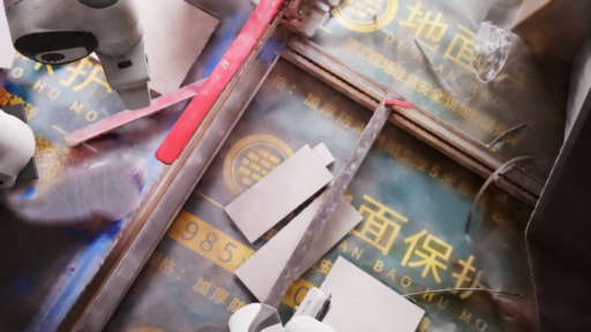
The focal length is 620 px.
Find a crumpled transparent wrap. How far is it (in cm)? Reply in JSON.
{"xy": [492, 44], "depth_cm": 149.0}
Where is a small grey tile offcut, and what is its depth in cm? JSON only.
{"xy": [323, 158], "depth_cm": 141.3}
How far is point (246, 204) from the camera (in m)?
1.372
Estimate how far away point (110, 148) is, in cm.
137.6
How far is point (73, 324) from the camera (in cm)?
115.0
